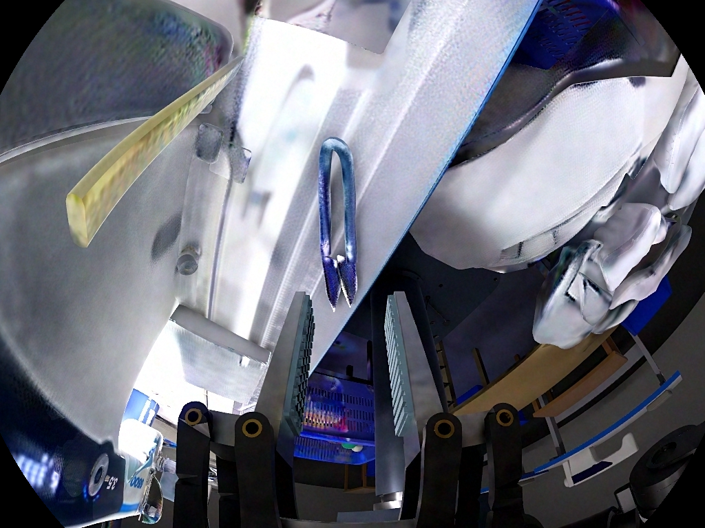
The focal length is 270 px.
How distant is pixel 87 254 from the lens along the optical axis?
0.231ft

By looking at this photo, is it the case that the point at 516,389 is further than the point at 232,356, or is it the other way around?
the point at 516,389

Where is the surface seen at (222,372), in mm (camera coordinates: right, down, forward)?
(-140, 117, 252)

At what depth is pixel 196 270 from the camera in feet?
0.64

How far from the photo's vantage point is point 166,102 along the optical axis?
0.08 m

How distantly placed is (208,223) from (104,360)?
0.12 metres

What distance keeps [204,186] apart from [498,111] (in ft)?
1.02

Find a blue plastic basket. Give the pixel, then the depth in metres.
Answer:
(358, 390), 1.048 metres

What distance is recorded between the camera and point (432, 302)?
0.84 metres

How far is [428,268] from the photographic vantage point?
76.7 centimetres

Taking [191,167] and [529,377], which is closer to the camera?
[191,167]

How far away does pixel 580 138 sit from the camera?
21.1 centimetres

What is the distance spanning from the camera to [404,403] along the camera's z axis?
0.08 meters

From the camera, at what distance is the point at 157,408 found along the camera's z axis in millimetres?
391

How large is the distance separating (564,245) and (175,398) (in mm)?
738

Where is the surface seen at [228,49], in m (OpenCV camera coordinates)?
(-0.062, -0.108, 0.095)

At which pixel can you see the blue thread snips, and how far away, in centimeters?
(349, 221), 16.2 centimeters

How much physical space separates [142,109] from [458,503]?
0.592 feet

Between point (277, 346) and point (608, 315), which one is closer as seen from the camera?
point (277, 346)
